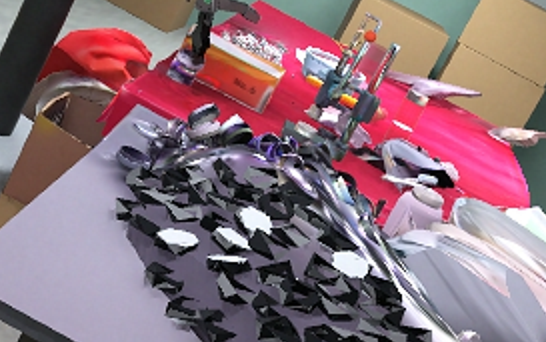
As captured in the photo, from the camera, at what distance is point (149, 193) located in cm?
223.7

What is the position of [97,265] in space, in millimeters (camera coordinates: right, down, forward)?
(-283, 151, 1961)

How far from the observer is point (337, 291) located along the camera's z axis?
2041 mm

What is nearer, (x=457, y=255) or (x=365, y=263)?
(x=365, y=263)

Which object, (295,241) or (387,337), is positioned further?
(295,241)

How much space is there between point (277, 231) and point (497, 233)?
38.71 inches

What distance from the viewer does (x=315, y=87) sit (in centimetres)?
410.3

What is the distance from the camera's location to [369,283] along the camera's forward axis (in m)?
2.06

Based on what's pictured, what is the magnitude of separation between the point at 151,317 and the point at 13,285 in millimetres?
234

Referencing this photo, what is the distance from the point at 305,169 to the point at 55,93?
5.083 feet

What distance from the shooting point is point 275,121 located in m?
3.38

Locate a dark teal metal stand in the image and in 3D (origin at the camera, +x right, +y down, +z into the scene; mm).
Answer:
(333, 87), at (158, -222, 3227)

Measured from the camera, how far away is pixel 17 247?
6.156 feet

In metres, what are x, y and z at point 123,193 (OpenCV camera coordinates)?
(-0.285, 0.042, 2.322)

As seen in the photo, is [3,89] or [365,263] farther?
[3,89]

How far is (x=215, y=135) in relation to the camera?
262.8 cm

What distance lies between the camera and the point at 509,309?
2.23 metres

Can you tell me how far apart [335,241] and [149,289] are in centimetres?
36.9
